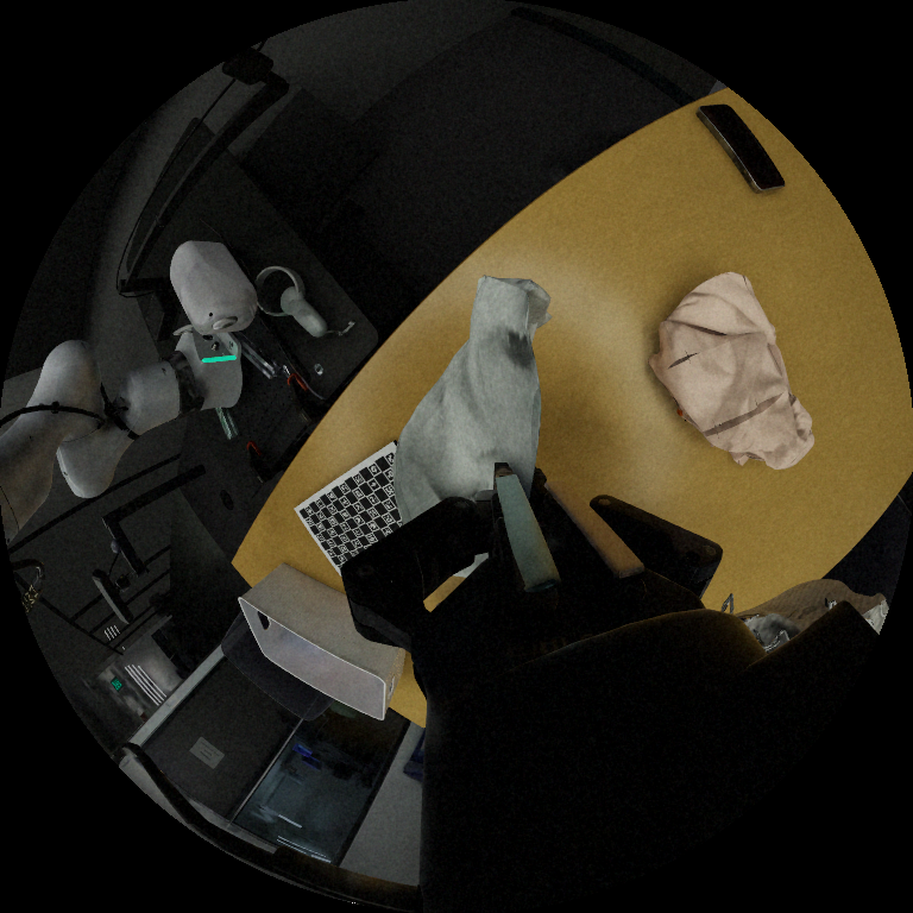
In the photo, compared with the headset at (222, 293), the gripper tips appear lower.
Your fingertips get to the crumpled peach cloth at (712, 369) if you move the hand 24.3 cm right, 7.1 cm up and 11.2 cm forward.
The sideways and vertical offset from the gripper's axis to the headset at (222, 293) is 33.0 cm left and 16.7 cm up.
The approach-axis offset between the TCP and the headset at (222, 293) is 19.2 cm.
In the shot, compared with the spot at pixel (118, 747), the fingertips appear higher.
